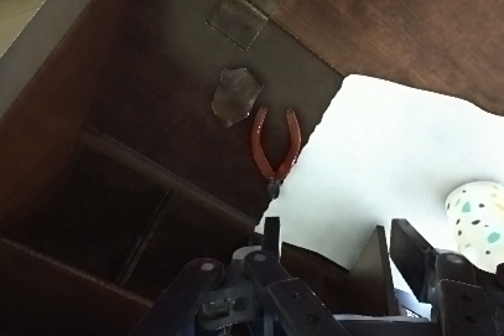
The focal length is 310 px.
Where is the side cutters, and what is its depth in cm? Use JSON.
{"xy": [289, 163], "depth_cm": 33.2}
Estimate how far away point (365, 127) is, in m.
0.303
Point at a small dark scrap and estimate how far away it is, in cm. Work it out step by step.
Pixel: (235, 88)
Endpoints: (217, 88), (252, 107)
Apparent size = sqrt((252 - 217)**2 + (107 - 88)**2) = 40 px
Physical size ~ 3.8 cm
Depth = focal length * physical size / apparent size = 310 * 3.8 / 40 = 29.4 cm
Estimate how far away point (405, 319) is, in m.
0.090
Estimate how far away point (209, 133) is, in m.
0.337
